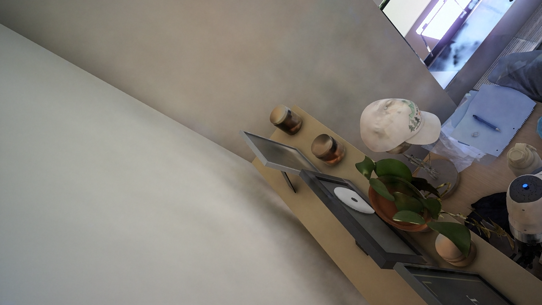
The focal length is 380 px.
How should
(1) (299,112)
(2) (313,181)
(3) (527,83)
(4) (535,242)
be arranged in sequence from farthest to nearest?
1. (3) (527,83)
2. (1) (299,112)
3. (4) (535,242)
4. (2) (313,181)

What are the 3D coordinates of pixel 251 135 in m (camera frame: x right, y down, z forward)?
(-0.054, -0.048, 1.057)

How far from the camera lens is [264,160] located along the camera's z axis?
2.971 ft

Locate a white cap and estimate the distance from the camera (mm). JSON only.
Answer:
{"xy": [402, 117], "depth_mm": 1158}

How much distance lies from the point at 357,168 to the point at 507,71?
3.370 ft

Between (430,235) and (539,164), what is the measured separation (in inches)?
27.83

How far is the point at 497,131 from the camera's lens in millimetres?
1510

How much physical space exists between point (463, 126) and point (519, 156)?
0.435 meters

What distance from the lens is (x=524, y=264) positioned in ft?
3.299

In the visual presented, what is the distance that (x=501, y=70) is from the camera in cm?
149.1

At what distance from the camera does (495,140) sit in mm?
1495

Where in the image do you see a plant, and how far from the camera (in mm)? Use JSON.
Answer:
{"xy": [398, 200], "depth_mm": 713}

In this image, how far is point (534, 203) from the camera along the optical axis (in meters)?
0.827

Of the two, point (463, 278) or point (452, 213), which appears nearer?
point (463, 278)

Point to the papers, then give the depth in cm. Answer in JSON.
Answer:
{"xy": [453, 146], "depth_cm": 159.4}

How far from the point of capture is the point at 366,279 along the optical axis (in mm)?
818

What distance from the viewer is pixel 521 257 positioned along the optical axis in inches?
40.85

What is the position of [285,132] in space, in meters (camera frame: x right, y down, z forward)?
(0.046, -0.062, 1.198)

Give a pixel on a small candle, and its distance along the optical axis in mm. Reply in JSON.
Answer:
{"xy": [321, 146], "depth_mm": 991}

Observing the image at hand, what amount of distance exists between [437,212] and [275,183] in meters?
0.558

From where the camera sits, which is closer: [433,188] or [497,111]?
[433,188]
